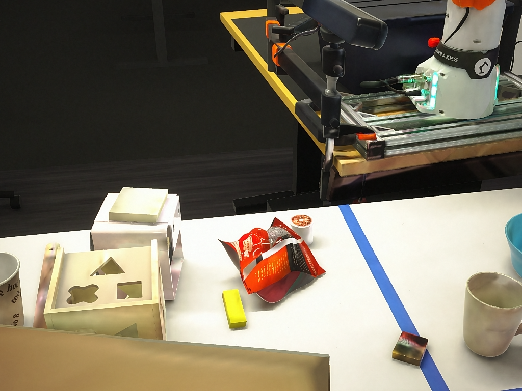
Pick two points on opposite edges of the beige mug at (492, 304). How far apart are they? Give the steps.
True span ~ 12.0 cm
Edges: (492, 271), (492, 356)
Span in pixels = 356 - 271 = 85 px
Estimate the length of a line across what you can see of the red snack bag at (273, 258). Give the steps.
True span ~ 12.1 cm
Edges: (255, 227), (292, 291)
Span in pixels = sqrt((292 - 255)**2 + (291 - 227)**2) = 74 px
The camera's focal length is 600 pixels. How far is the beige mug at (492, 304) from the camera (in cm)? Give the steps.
Depth = focal length * true span / span in pixels = 600 * 12.0 / 85 = 84.7 cm
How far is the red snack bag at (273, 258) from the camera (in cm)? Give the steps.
Depth = focal length * true span / span in pixels = 600 * 12.1 / 74 = 98.1 cm
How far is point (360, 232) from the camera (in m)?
1.132
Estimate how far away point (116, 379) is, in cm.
65.2
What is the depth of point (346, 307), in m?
0.954
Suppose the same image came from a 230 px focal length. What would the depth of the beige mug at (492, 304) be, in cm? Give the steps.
Depth = focal length * true span / span in pixels = 230 * 12.0 / 85 = 32.5 cm
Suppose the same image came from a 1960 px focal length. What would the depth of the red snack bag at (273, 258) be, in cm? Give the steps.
Depth = focal length * true span / span in pixels = 1960 * 12.1 / 74 = 320.5 cm
